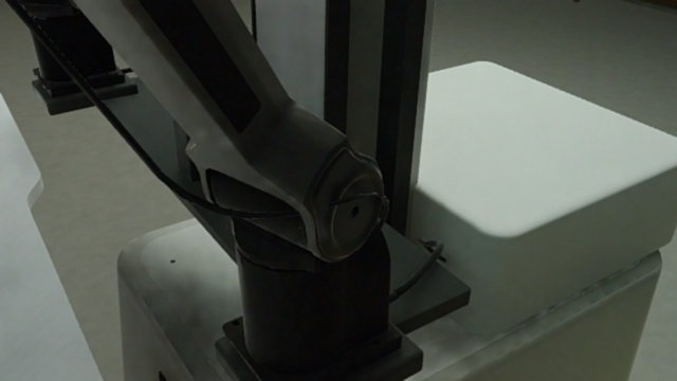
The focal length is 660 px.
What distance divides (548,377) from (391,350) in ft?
1.618

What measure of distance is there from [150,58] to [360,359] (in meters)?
0.249

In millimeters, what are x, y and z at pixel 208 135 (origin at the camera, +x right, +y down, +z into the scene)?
(-63, -26, 317)

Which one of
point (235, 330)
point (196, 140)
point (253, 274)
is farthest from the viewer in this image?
point (235, 330)

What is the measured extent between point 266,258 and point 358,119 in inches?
14.31

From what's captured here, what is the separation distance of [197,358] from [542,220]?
43.0cm

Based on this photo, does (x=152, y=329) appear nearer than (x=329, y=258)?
No

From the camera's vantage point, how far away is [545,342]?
0.823 m

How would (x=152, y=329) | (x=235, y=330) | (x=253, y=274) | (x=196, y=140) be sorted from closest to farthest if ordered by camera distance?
(x=196, y=140) → (x=253, y=274) → (x=235, y=330) → (x=152, y=329)

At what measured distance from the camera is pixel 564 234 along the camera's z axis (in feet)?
2.594

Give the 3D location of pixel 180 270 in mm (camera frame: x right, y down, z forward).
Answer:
(-218, 110, 908)

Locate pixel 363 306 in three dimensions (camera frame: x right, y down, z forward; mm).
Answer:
(16, 75, 427)

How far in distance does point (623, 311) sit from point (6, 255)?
30.72 inches

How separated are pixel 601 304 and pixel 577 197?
0.565ft

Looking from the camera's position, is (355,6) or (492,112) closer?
(355,6)

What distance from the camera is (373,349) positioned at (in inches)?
17.23

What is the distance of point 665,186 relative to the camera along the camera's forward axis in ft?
2.929

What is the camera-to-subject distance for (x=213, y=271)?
2.978 ft

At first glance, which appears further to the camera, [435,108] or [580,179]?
[435,108]

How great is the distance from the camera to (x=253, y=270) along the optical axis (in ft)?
1.264

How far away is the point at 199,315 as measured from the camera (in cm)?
82.9

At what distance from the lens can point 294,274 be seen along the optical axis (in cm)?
37.7

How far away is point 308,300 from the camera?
389 mm
